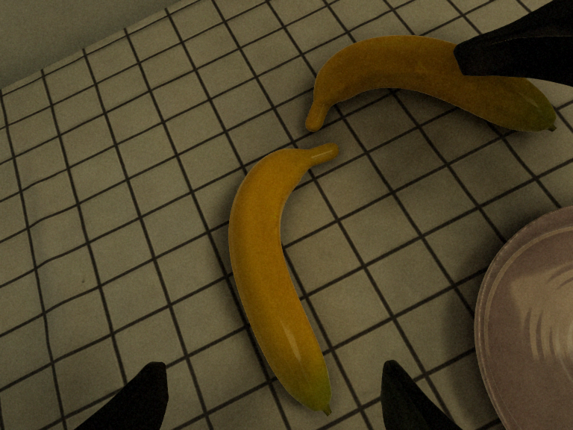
Say the depth of the yellow banana at 383,54. Give it in centimeters. -> About 25.4 centimeters
Say the depth of the spot at pixel 276,428. Give it in centimeters. -> About 21.8 centimeters
Say the depth of the spot at pixel 145,427. Give it in centimeters. -> About 12.4 centimeters
Say the depth of the spot at pixel 556,59. Give it in centimeters. -> About 17.6 centimeters
